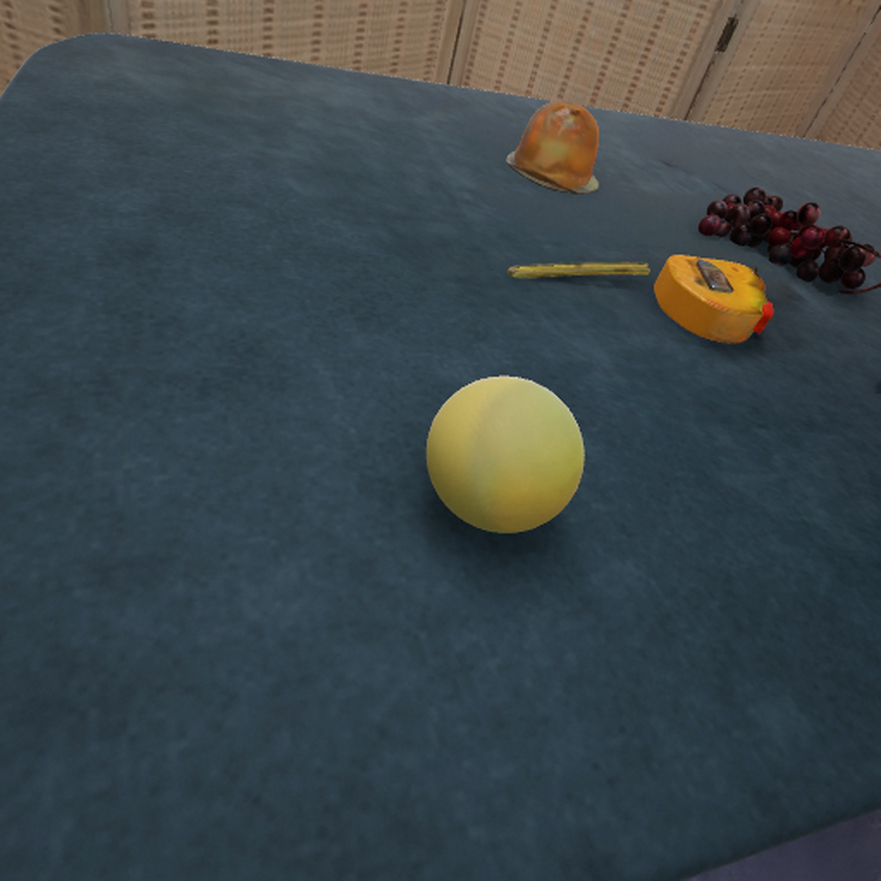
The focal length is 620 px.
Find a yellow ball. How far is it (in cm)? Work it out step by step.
Pixel: (522, 480)
Edge pixels: (426, 455), (584, 455)
Span in the image = 584 - 426 = 158 px
Real span ≈ 5.8 cm
Distance from the camera = focal length * real span / span in the image = 620 * 5.8 / 158 = 22.8 cm
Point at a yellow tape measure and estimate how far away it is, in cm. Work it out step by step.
Pixel: (708, 284)
Edge pixels: (654, 287), (772, 311)
Span in the image = sqrt((772 - 654)^2 + (311 - 287)^2) = 120 px
Real span ≈ 7.5 cm
Distance from the camera = focal length * real span / span in the image = 620 * 7.5 / 120 = 38.8 cm
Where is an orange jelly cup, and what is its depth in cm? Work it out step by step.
Pixel: (539, 157)
Edge pixels: (527, 125), (593, 166)
Span in the image = sqrt((593 - 527)^2 + (166 - 125)^2) = 78 px
Real span ≈ 6.6 cm
Distance from the camera = focal length * real span / span in the image = 620 * 6.6 / 78 = 52.5 cm
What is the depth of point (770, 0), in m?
1.114
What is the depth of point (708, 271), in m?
0.409
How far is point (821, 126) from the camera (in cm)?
147.8
